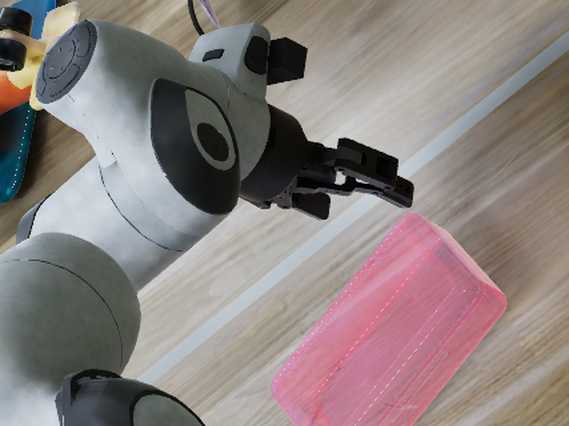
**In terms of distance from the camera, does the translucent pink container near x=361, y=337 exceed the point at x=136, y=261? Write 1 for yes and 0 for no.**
1

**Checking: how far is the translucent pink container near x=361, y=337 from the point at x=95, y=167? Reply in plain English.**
I'd say 0.4 meters.

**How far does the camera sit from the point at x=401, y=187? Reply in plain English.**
Depth: 1.9 meters.

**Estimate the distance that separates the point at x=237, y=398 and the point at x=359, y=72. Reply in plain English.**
Roughly 0.3 meters.

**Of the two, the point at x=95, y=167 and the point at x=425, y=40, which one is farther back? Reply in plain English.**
Farther: the point at x=425, y=40

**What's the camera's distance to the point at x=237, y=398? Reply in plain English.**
It's roughly 2.1 meters from the lens.

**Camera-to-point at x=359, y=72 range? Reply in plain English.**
Looks like 2.1 meters.

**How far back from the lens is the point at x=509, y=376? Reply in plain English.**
I'd estimate 1.9 meters.

